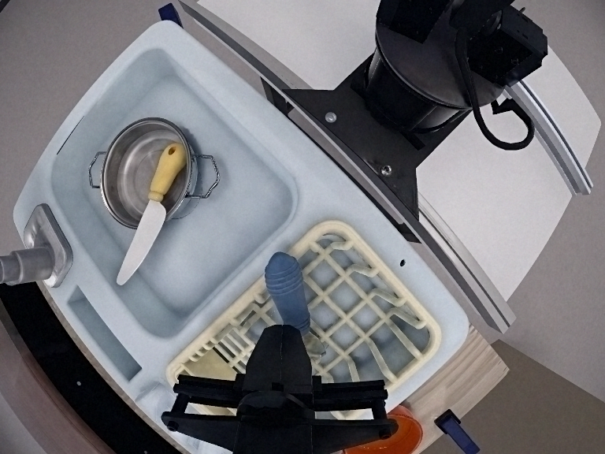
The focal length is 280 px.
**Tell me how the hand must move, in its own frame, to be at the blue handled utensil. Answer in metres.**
right 0.002 metres / up 0.030 metres / forward 0.017 metres

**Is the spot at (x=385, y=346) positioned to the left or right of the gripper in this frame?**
right

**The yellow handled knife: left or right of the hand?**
left

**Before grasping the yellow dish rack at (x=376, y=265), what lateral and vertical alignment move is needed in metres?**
right 0.060 metres / up 0.033 metres

